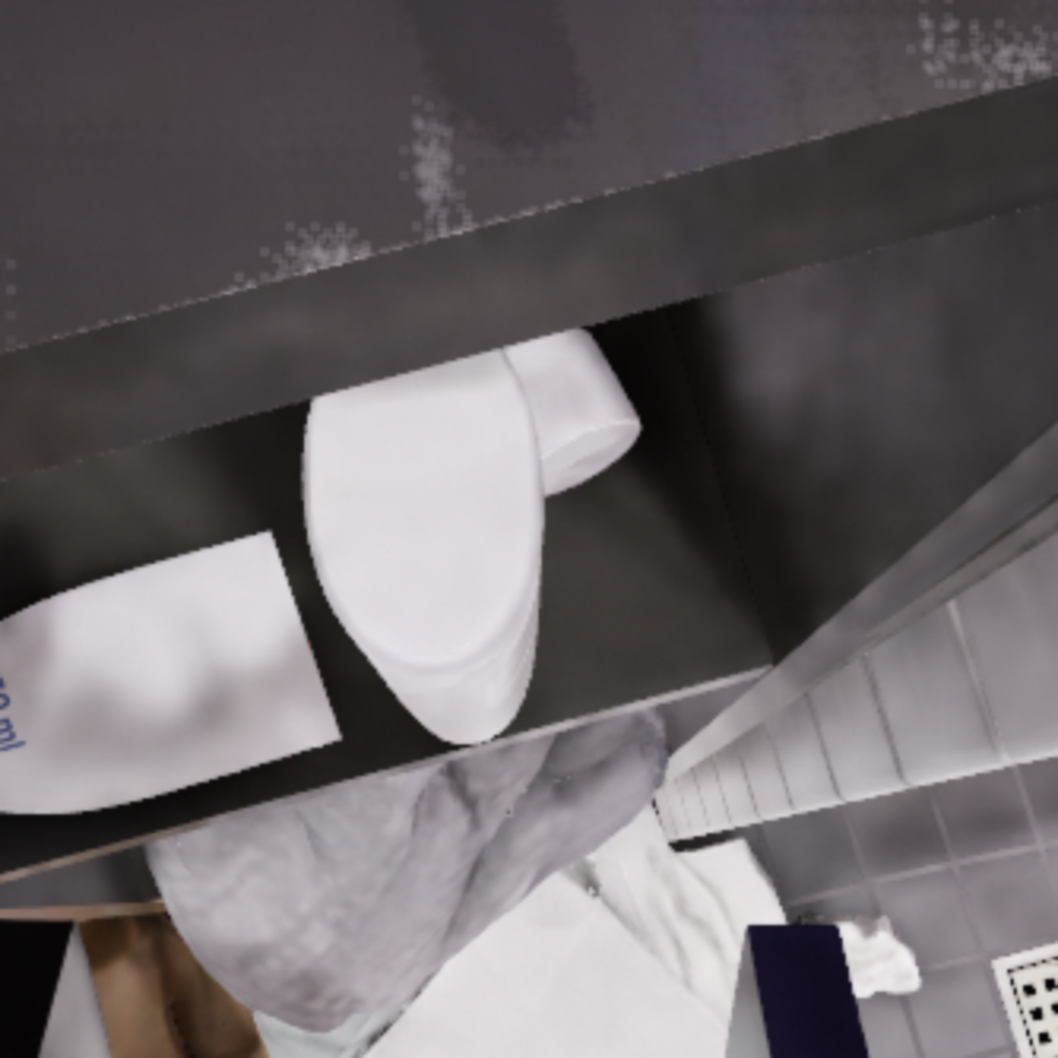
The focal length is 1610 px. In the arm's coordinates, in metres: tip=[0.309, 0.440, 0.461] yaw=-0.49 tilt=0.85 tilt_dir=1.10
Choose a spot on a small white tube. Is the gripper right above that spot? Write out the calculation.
Small white tube: at (175, 695)
Spot straight below the gripper: (496, 897)
Gap right in the image ~ -0.058 m
Gap up in the image ~ 0.041 m
Image right, in the arm's axes = (cos(yaw), sin(yaw)) = (cos(-0.49), sin(-0.49)) = (0.882, -0.471)
Image up, in the arm's axes = (-sin(yaw), cos(yaw)) = (0.471, 0.882)
Move = gap right * image right + gap up * image up = -0.058 * (0.882, -0.471) + 0.041 * (0.471, 0.882) = (-0.032, 0.063) m
Goal = tip + move = (0.309, 0.440) + (-0.032, 0.063) = (0.277, 0.503) m
Length of the move = sqrt((-0.032)**2 + 0.063**2) = 0.071 m
Lined up (within 0.02 m)? 0.071 >= 0.02, so no
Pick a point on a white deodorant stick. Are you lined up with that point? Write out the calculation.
White deodorant stick: at (397, 502)
Spot straight below the gripper: (496, 897)
Gap right in the image ~ -0.008 m
Gap up in the image ~ 0.053 m
Image right, in the arm's axes = (cos(yaw), sin(yaw)) = (cos(-0.49), sin(-0.49)) = (0.882, -0.471)
Image up, in the arm's axes = (-sin(yaw), cos(yaw)) = (0.471, 0.882)
Move = gap right * image right + gap up * image up = -0.008 * (0.882, -0.471) + 0.053 * (0.471, 0.882) = (0.018, 0.051) m
Goal = tip + move = (0.309, 0.440) + (0.018, 0.051) = (0.327, 0.491) m
Length of the move = sqrt(0.018**2 + 0.051**2) = 0.054 m
Lined up (within 0.02 m)? 0.054 >= 0.02, so no
